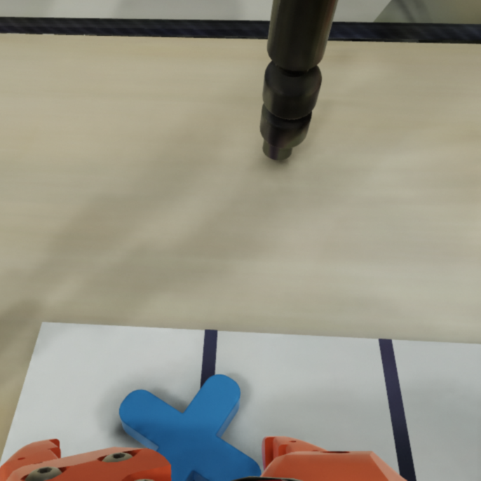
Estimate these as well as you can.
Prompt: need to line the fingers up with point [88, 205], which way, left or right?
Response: left

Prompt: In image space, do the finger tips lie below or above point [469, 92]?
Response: below

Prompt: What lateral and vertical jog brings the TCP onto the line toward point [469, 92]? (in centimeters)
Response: right by 13.7; up by 13.7

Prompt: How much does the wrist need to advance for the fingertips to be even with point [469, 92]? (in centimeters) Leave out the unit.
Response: 13.9

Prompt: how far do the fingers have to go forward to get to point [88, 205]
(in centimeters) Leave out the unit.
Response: 8.9

